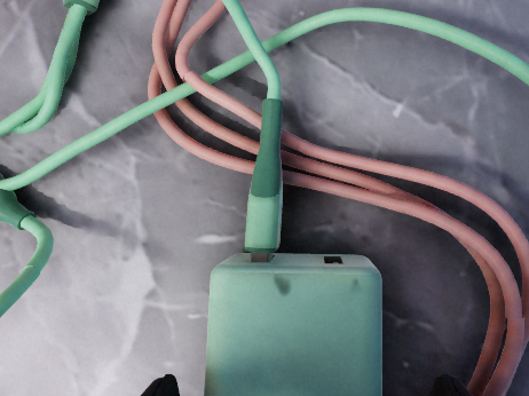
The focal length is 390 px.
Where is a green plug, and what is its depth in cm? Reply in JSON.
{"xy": [322, 356], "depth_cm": 8.5}
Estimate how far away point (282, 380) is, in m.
0.084
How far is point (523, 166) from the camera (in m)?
0.117
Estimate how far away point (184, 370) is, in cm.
10.9
